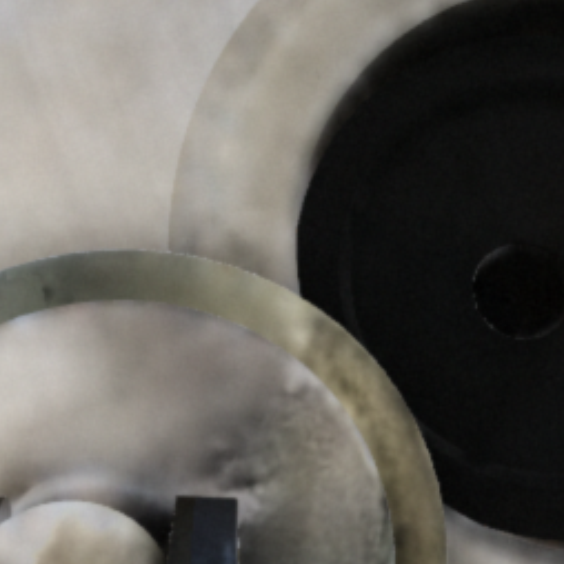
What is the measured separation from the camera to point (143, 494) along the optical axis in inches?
3.55

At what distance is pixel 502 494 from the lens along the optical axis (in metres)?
0.134

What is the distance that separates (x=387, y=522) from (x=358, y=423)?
0.040ft

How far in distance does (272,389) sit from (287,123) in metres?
0.045

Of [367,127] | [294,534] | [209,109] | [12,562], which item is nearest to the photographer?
[12,562]

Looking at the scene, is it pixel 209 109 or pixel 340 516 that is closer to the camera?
pixel 340 516

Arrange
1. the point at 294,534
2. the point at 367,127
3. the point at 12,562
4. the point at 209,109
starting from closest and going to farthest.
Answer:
the point at 12,562 < the point at 294,534 < the point at 209,109 < the point at 367,127

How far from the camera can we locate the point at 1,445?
0.094 metres

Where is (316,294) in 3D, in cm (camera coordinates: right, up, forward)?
(0.6, -0.2, 13.9)

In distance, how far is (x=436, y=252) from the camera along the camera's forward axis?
5.99 inches

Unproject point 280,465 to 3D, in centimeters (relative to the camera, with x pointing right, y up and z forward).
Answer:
(0.0, -2.2, 9.6)

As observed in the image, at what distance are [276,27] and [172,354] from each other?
5.8 cm

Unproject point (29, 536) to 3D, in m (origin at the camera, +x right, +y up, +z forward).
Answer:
(-0.024, -0.024, 0.076)

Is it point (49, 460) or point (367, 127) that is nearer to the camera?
point (49, 460)

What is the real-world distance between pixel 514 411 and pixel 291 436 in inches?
2.41

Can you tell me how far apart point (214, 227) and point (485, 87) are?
61 mm

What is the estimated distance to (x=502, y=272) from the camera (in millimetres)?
176

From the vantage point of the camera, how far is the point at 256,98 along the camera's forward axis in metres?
0.124

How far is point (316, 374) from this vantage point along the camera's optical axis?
101mm

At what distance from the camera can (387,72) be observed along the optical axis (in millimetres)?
143

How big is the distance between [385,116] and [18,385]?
0.270 feet

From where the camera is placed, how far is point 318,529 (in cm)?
9.6

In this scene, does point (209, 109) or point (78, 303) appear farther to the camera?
point (209, 109)
